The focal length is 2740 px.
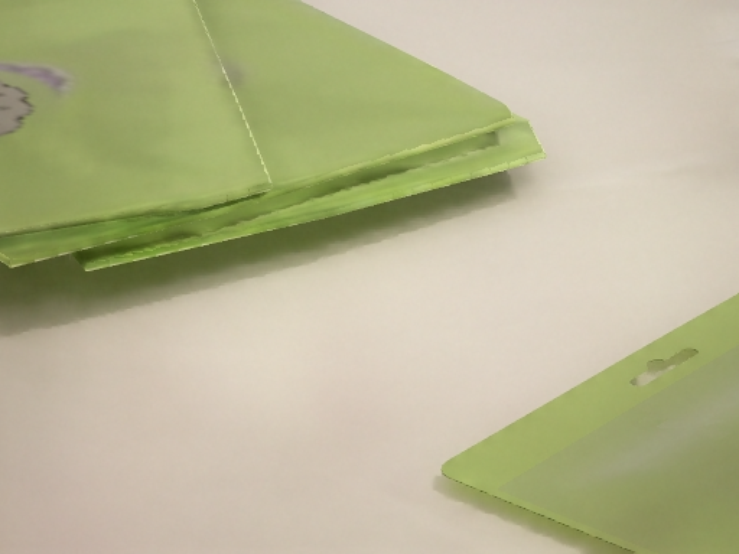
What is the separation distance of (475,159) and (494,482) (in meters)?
0.126

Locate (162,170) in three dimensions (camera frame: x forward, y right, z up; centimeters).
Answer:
(54.2, -4.1, 2.1)

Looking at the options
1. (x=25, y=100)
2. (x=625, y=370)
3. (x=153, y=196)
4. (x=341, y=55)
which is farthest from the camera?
(x=341, y=55)

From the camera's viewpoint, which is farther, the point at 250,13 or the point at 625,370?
the point at 250,13

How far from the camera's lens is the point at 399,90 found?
59.2 centimetres

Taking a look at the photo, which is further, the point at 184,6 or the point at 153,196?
the point at 184,6

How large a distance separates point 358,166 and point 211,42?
77 mm

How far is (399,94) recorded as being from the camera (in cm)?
58.9

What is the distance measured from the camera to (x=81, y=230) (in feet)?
1.714

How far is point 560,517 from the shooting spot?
0.446m

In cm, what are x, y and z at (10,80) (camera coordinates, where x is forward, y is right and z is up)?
(58.6, -7.7, 4.2)

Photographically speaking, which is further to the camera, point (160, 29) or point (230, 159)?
point (160, 29)

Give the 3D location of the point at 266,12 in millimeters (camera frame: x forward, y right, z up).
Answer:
(645, -24, 62)

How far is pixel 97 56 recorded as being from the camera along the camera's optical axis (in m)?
0.604

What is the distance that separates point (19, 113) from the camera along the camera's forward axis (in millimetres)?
568

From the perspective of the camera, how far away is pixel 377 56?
0.613 metres

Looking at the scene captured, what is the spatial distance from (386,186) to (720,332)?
0.082m

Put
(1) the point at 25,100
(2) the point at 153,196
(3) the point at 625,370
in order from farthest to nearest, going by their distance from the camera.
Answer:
1. (1) the point at 25,100
2. (2) the point at 153,196
3. (3) the point at 625,370

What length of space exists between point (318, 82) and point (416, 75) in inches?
0.87

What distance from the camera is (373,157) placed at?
1.818 feet

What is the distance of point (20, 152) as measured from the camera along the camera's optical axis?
21.70 inches

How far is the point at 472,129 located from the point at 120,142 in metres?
0.073

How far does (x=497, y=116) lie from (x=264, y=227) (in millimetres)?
67
